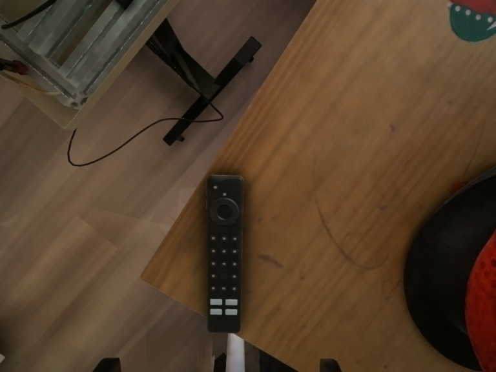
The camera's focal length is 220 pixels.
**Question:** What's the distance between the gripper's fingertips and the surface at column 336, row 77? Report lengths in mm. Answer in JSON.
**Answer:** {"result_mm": 218}

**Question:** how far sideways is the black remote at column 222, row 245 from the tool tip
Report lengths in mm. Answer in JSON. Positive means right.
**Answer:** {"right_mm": -11}

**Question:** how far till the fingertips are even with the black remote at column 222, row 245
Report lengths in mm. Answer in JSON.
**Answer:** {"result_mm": 91}

